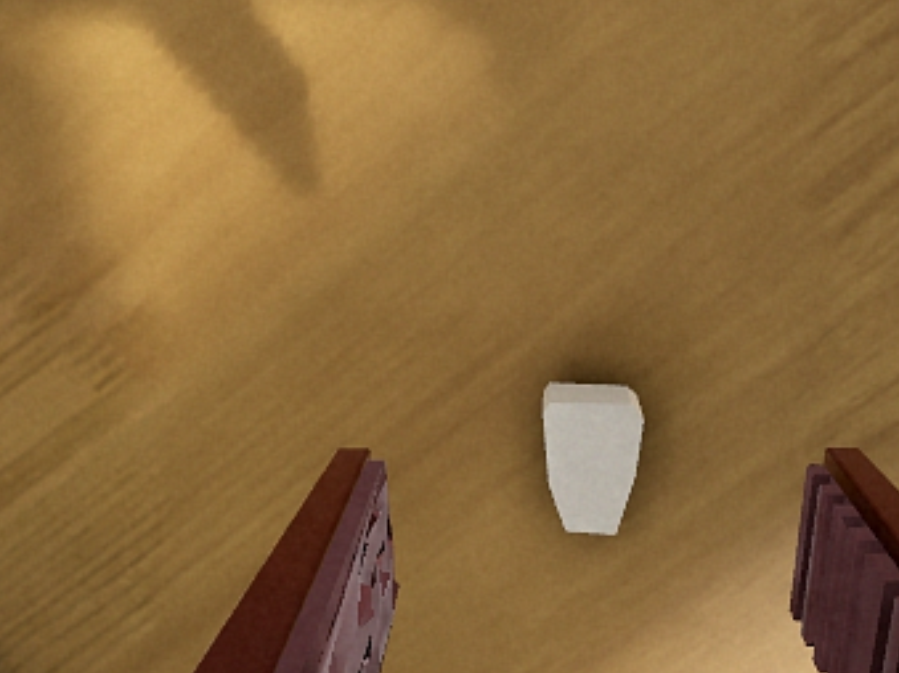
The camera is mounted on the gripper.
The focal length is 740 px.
### teleop check: sideways distance from claw to point (566, 502)?
left 0.1cm

### Tell me whether the jaws would still fall short of the small white block at (587, 496) once pushed 3cm along their axis.
yes

### Forward distance along the gripper's axis, fingertips to point (566, 502)?
roughly 6.3cm

